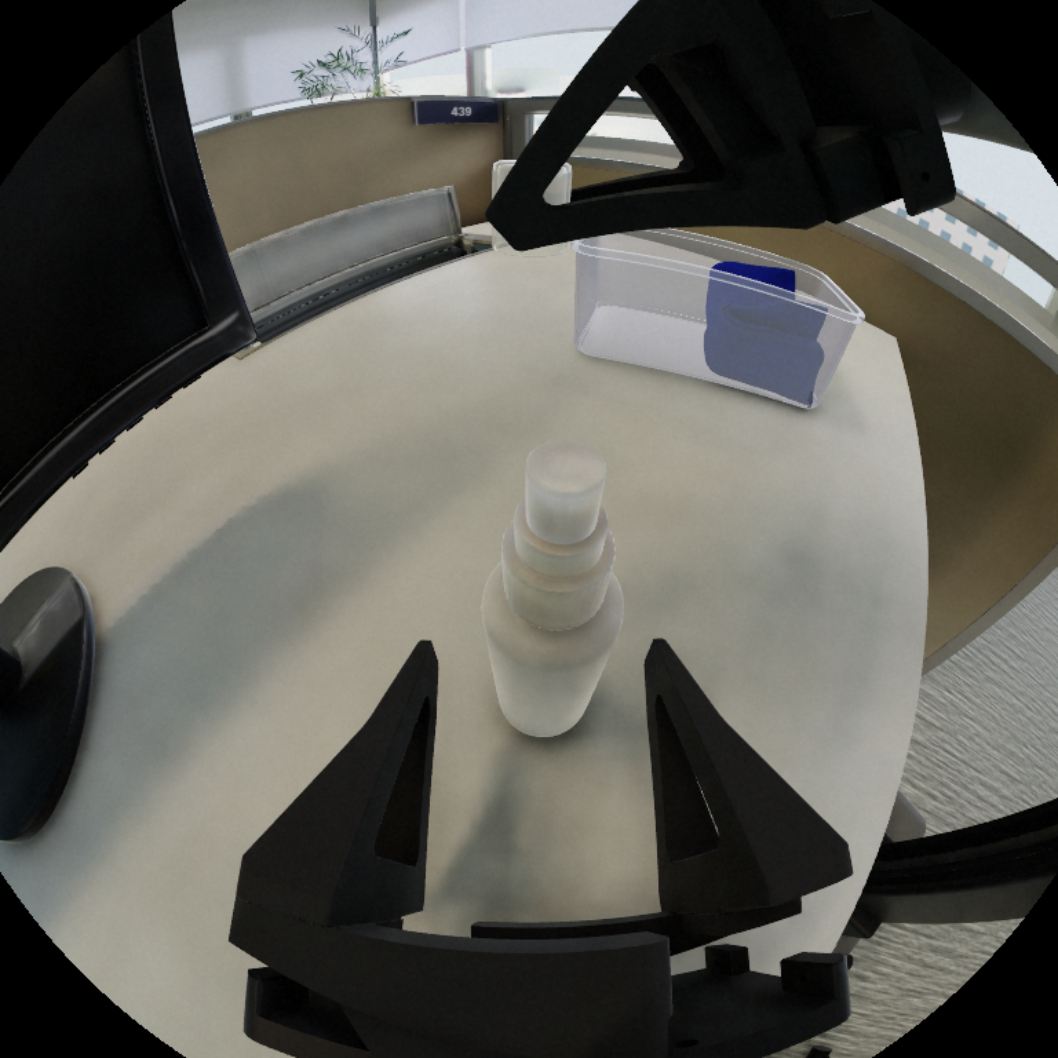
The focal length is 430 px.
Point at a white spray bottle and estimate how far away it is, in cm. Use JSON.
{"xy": [568, 568], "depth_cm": 8.0}
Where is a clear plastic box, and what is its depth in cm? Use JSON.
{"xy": [700, 307], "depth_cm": 27.1}
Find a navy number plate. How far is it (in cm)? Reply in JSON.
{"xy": [492, 115], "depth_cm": 58.7}
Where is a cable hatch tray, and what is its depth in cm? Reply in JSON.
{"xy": [266, 332], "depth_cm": 50.3}
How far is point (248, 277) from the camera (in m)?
0.42
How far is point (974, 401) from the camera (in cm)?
43.1
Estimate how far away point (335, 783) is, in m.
0.07
